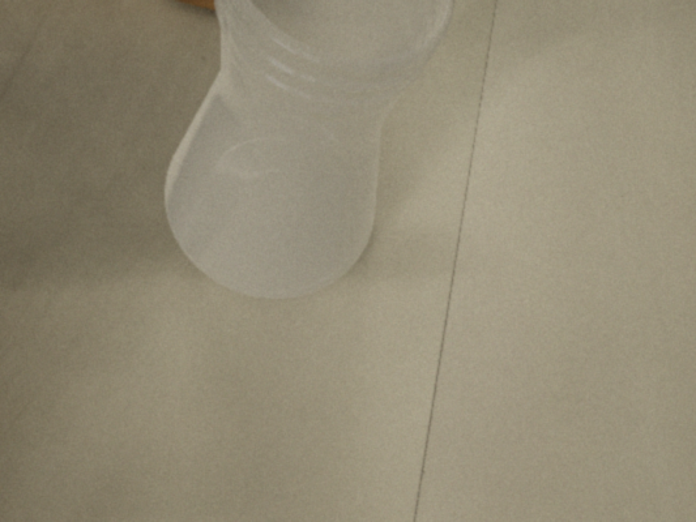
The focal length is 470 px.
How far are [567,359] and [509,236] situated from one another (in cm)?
6.7

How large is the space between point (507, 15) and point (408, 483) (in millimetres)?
264

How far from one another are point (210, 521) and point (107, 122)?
0.164 metres

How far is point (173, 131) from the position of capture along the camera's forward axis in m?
0.210

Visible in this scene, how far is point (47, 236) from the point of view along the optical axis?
0.187 metres

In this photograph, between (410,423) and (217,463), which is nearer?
(217,463)

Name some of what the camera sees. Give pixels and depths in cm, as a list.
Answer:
- translucent bottle (314, 65): 8.6 cm

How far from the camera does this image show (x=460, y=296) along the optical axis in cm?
22.3

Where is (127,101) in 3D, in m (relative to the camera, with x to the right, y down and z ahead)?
(-0.094, -0.069, 0.208)

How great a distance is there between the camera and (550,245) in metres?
0.243

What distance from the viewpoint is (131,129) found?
0.206 m

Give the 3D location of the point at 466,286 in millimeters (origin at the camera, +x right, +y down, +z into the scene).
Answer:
(58, 12, 225)

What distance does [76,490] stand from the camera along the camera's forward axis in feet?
0.554

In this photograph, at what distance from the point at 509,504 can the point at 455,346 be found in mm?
72

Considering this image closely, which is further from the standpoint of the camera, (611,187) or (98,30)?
(611,187)

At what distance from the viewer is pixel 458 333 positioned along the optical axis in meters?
0.218

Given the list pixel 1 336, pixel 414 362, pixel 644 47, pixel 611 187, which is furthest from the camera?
pixel 644 47

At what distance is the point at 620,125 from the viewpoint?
27.8cm
